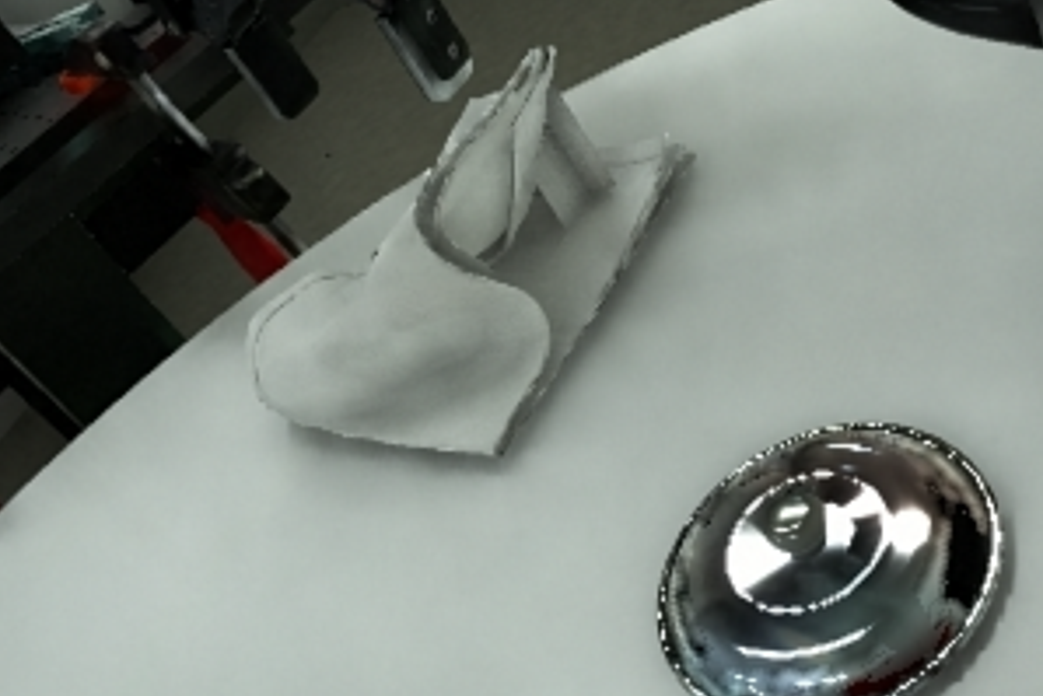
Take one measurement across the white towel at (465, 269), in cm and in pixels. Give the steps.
Physical size ≈ 15.5 cm
Edges: (342, 433), (577, 123)
Apparent size = √((577 − 342)² + (433 − 123)²) = 389 px
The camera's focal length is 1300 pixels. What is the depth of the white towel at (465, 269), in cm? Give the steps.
Distance from the camera = focal length × physical size ÷ apparent size = 1300 × 15.5 ÷ 389 = 51.8 cm
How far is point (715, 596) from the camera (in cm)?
34.6
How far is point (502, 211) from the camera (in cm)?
52.9
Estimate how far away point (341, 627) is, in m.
0.434
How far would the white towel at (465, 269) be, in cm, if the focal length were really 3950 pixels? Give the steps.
Distance from the camera = focal length × physical size ÷ apparent size = 3950 × 15.5 ÷ 389 = 157.4 cm
